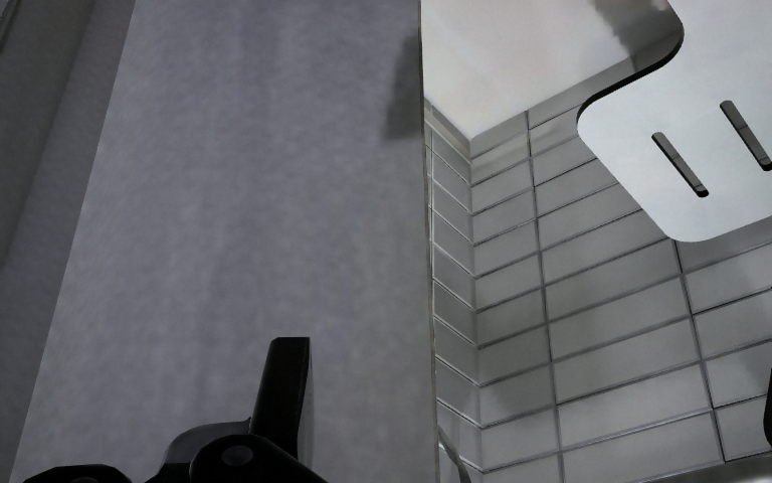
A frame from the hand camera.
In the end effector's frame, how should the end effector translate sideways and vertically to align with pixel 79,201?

left: 189 mm and down: 53 mm

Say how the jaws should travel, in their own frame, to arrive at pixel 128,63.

left: 137 mm, up: 29 mm and forward: 233 mm

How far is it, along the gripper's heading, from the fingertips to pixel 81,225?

about 168 mm

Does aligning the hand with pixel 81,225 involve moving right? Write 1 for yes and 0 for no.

0

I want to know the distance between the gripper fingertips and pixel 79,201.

about 359 mm

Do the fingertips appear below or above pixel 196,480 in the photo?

above

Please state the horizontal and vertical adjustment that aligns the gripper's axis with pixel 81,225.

left: 144 mm and down: 26 mm

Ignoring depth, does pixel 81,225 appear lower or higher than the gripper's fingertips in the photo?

higher

